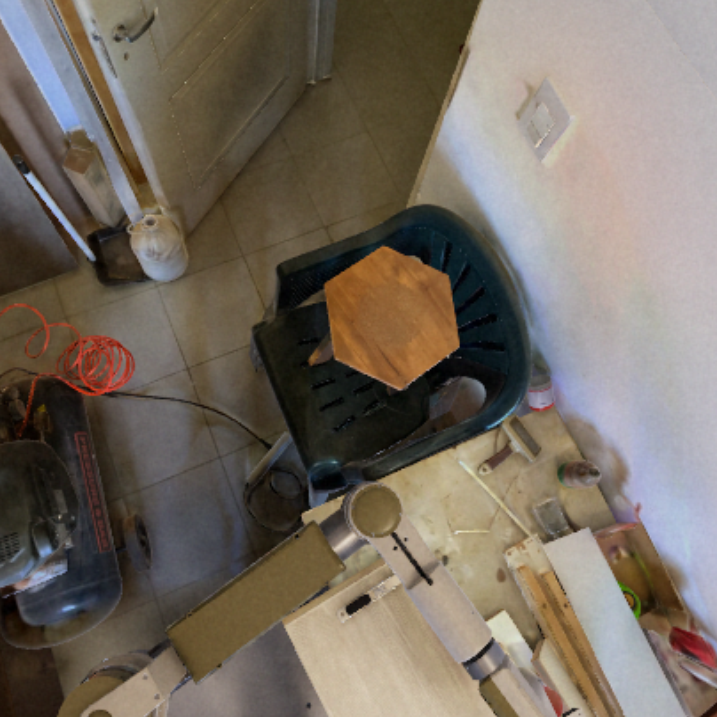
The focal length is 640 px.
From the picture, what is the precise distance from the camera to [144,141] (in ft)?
5.282

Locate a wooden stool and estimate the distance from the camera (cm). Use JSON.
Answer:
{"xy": [366, 334], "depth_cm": 120.2}

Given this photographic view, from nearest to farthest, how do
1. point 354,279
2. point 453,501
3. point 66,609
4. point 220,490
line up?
point 354,279, point 453,501, point 66,609, point 220,490

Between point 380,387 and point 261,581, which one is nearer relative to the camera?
point 261,581

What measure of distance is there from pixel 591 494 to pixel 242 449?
111.1cm

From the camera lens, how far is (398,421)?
156.2 centimetres

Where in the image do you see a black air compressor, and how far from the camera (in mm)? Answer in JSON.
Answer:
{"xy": [66, 593], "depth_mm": 1572}

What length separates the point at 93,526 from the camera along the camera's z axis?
167.7 cm

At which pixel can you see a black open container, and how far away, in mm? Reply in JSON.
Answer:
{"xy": [116, 258], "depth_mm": 2180}

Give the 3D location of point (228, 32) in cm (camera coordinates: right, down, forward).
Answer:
(-35.6, -88.6, 166.7)

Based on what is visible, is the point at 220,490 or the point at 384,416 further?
the point at 220,490

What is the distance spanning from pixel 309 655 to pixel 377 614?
0.141 meters

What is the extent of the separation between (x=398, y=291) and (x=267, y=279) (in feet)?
3.516

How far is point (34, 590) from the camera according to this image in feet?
5.108

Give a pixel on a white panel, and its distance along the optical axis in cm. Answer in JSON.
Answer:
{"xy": [614, 629], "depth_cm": 122.9}

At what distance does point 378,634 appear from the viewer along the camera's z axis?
47.87 inches

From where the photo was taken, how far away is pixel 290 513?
2.020 m

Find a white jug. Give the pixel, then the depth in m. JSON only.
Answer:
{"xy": [162, 260], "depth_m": 1.991}

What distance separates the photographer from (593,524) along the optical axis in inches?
52.24

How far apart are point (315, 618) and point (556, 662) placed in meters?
0.451

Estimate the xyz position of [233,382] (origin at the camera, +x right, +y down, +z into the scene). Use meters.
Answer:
(-0.417, 0.076, 2.109)

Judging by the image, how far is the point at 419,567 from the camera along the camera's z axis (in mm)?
768
